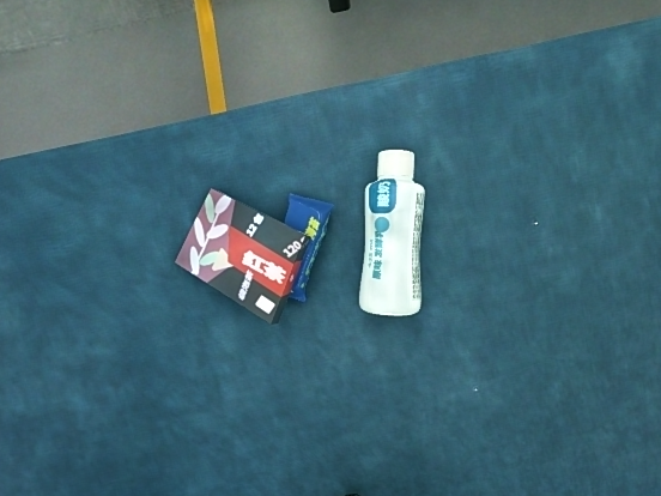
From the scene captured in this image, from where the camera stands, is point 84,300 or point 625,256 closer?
point 625,256

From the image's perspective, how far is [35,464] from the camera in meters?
0.543

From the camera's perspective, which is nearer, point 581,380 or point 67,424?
point 581,380

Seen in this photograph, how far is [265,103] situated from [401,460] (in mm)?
443

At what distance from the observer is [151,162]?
0.527m

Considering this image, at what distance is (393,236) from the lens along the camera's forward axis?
0.447 meters

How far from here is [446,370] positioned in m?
0.507

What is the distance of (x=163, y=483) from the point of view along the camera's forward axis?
1.746ft

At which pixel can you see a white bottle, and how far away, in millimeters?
(405, 203), 445 millimeters

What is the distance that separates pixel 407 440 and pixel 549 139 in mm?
377

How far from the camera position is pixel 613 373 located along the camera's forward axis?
1.619ft

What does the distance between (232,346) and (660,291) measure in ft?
1.602

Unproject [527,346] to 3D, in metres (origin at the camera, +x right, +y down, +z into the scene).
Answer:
(0.224, 0.112, 0.500)

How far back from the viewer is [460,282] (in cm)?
50.4

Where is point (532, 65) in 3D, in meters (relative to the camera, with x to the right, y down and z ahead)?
(0.225, -0.203, 0.495)

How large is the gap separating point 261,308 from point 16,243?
32.1cm

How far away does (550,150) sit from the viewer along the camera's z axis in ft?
1.623
